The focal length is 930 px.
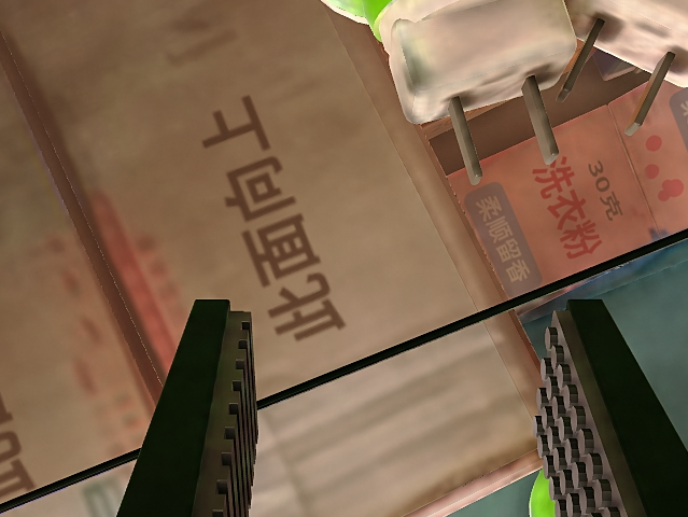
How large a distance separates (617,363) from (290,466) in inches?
6.24

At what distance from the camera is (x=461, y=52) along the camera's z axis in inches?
5.68

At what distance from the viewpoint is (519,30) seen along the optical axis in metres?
0.145

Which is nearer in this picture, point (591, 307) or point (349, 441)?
point (591, 307)

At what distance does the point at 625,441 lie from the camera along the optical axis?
0.334ft

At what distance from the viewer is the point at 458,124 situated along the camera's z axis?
15.0 cm

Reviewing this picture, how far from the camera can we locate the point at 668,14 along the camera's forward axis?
14.7cm

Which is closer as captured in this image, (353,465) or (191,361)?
(191,361)

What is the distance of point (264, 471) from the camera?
0.843 feet

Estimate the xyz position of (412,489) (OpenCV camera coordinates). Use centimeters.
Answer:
(1.9, 6.4, 25.8)

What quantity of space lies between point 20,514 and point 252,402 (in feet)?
0.519

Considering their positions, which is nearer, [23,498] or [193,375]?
[193,375]

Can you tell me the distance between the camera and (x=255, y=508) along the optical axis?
25.5cm

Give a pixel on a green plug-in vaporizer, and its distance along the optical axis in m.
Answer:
(455, 64), 0.144 m

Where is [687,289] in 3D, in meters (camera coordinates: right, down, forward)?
(0.163, 0.015, 0.443)

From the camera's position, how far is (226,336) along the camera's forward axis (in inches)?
4.71

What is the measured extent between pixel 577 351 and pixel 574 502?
0.019m

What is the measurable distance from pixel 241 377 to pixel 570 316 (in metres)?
0.045
